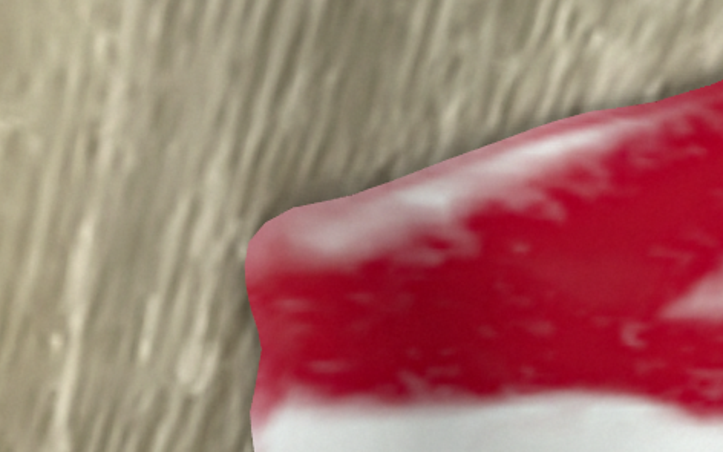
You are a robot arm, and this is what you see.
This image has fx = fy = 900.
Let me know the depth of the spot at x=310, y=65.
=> 14.8 centimetres.
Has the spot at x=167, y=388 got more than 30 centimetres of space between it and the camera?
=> No.
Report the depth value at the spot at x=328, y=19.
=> 14.6 centimetres.
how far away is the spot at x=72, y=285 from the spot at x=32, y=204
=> 1.6 centimetres.
